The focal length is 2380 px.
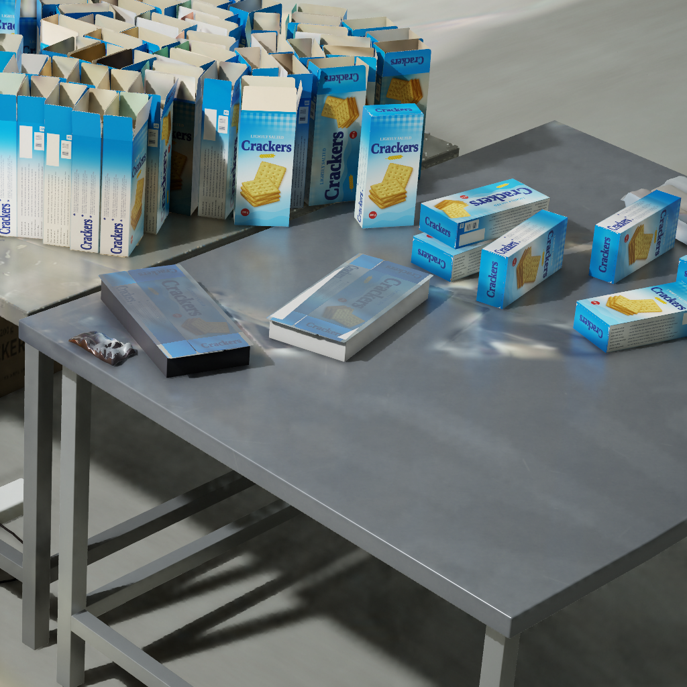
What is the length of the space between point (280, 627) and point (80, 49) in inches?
49.60

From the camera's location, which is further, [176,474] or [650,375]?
[176,474]

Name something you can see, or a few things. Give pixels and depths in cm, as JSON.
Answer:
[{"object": "flat cracker box", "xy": [168, 308], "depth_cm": 434.2}, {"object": "open cracker box", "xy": [270, 192], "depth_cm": 477.8}, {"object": "sealed cracker box", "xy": [448, 221], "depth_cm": 463.1}]

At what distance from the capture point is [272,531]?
5291mm

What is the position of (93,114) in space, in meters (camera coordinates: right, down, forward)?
(-0.473, -0.433, 4.498)

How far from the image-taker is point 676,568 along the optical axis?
17.300 feet

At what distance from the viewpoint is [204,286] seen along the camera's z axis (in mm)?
4544

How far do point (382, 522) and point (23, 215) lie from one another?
1212 millimetres

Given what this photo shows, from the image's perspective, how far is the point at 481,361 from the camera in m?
4.35

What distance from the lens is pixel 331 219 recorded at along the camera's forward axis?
15.968 feet

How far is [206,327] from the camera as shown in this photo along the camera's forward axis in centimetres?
428.7

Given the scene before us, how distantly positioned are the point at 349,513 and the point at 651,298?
3.109ft

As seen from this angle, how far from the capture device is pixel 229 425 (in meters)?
4.07

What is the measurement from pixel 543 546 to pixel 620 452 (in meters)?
0.36

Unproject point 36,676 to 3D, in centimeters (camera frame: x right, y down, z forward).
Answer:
(-61.2, 66.4, 474.2)

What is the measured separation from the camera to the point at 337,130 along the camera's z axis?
4.86 metres

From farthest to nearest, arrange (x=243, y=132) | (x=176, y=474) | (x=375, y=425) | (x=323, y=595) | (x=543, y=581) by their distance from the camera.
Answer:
(x=176, y=474) → (x=323, y=595) → (x=243, y=132) → (x=375, y=425) → (x=543, y=581)
